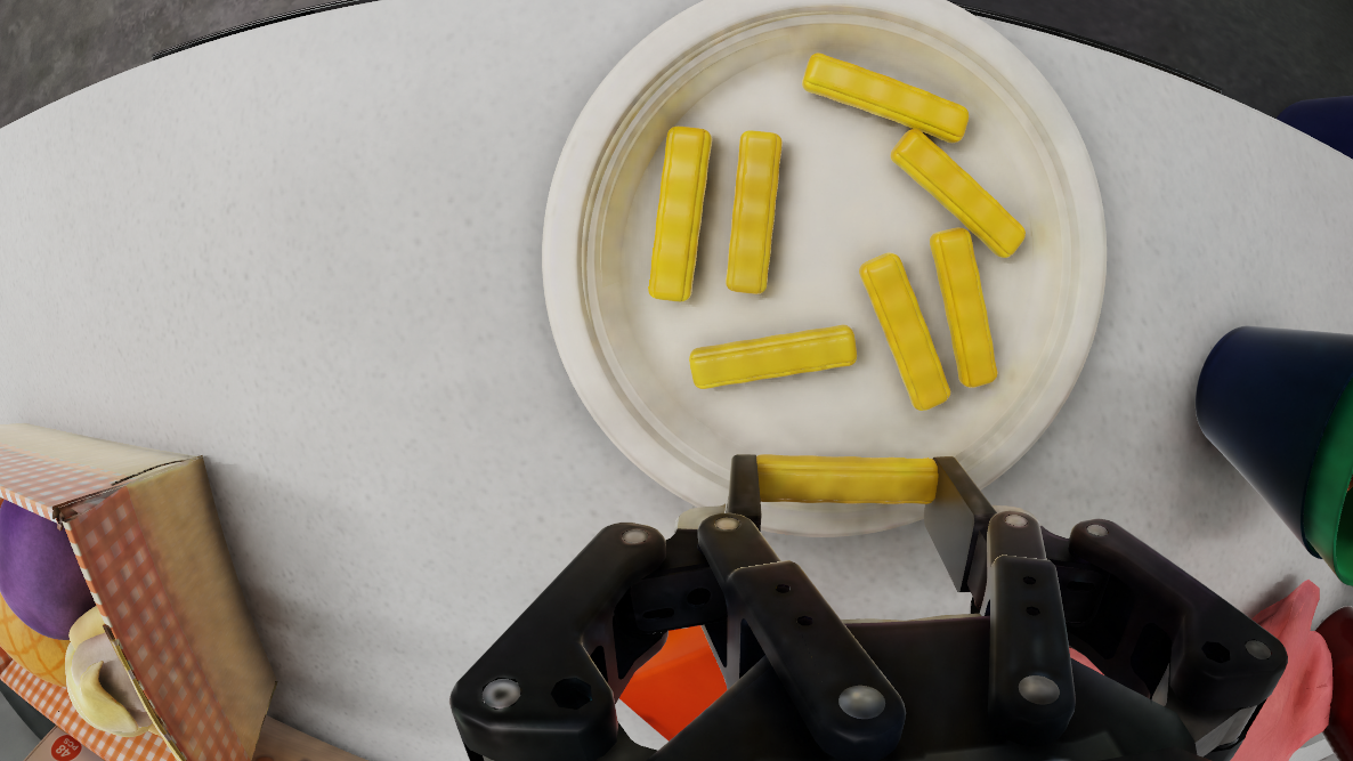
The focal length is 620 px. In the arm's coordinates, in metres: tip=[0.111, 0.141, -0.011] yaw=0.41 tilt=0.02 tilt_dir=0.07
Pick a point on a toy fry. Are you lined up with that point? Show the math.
Toy fry: pixel (760, 219)
Where the gripper would land: (823, 433)
Gap right in the picture ≈ -0.024 m
Gap up in the picture ≈ 0.071 m
Picture right, in the arm's axes = (cos(yaw), sin(yaw)) = (cos(0.41), sin(0.41)) = (0.917, 0.399)
Picture up, in the arm's axes = (-sin(yaw), cos(yaw)) = (-0.399, 0.917)
Move = gap right × picture right + gap up × picture up = -0.024 × (0.917, 0.399) + 0.071 × (-0.399, 0.917) = (-0.050, 0.056) m
New position = tip + move = (0.111, 0.141) + (-0.050, 0.056) = (0.061, 0.197) m
Length of the move = √((-0.050)² + 0.056²) = 0.075 m
Lined up (within 0.02 m)? 0.075 ≥ 0.02, so no
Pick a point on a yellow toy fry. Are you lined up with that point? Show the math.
Yellow toy fry: pixel (712, 365)
Where the gripper would land: (823, 433)
Gap right in the picture ≈ -0.037 m
Gap up in the picture ≈ 0.026 m
Picture right, in the arm's axes = (cos(yaw), sin(yaw)) = (cos(0.41), sin(0.41)) = (0.917, 0.399)
Picture up, in the arm's axes = (-sin(yaw), cos(yaw)) = (-0.399, 0.917)
Move = gap right × picture right + gap up × picture up = -0.037 × (0.917, 0.399) + 0.026 × (-0.399, 0.917) = (-0.044, 0.009) m
New position = tip + move = (0.111, 0.141) + (-0.044, 0.009) = (0.067, 0.150) m
Length of the move = √((-0.044)² + 0.009²) = 0.045 m
Lined up (within 0.02 m)? 0.045 ≥ 0.02, so no
